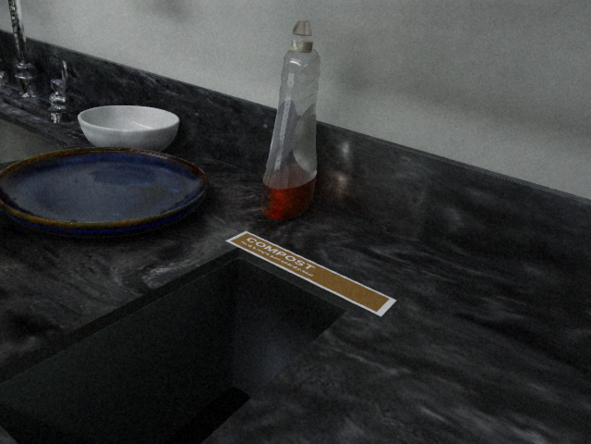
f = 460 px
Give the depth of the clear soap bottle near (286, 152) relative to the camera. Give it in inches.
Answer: 20.4 inches
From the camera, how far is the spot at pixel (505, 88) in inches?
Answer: 17.9 inches
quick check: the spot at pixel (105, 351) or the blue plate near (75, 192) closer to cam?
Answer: the spot at pixel (105, 351)
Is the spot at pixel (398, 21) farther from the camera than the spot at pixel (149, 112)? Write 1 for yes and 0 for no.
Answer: 0
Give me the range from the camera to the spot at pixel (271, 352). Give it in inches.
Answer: 20.2 inches
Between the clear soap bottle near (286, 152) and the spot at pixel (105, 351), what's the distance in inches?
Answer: 10.6 inches
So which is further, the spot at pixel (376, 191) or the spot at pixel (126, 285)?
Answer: the spot at pixel (376, 191)
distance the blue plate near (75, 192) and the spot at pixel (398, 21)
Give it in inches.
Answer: 16.2 inches
